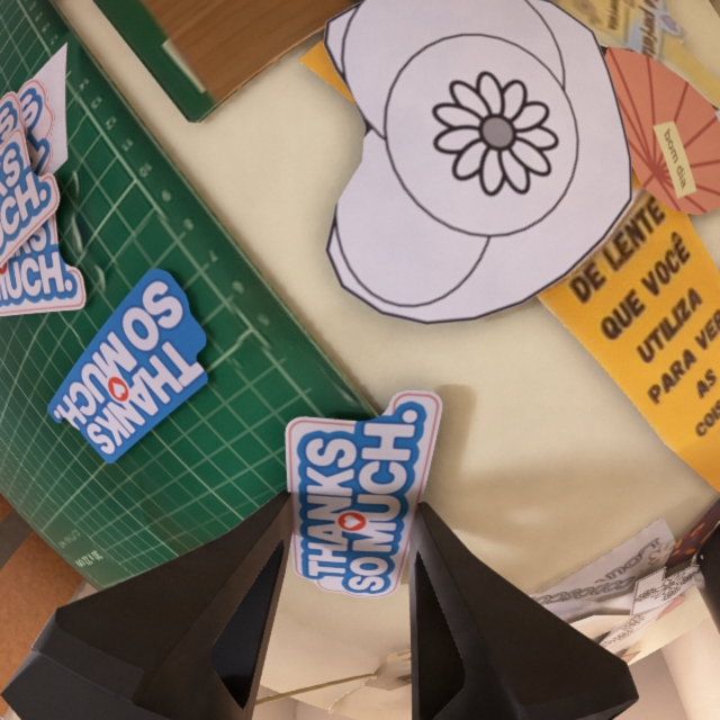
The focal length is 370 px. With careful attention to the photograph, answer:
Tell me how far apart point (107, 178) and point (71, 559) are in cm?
21.2

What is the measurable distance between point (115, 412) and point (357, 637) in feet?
0.507

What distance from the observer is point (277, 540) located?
8.2 centimetres

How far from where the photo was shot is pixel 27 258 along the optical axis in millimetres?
80

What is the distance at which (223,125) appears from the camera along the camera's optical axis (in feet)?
0.231

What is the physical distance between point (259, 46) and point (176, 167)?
1.39 inches

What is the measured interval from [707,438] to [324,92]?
0.167 meters

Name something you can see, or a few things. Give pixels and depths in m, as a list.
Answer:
- blue edged sticker [146,376]: 0.092 m
- white edged sticker [353,476]: 0.094 m

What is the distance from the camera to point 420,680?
64mm

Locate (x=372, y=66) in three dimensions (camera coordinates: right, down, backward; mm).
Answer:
(3, -62, -60)

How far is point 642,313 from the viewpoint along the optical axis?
0.257ft

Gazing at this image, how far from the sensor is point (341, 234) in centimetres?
7.5

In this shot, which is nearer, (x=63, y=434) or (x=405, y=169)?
(x=405, y=169)

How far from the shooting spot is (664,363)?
0.273 feet

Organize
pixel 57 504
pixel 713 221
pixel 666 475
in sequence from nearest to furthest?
pixel 713 221 → pixel 666 475 → pixel 57 504

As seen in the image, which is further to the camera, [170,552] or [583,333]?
[170,552]

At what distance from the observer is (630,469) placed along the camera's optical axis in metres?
0.102

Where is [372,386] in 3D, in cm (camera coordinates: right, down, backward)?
(0.3, 0.7, -9.4)
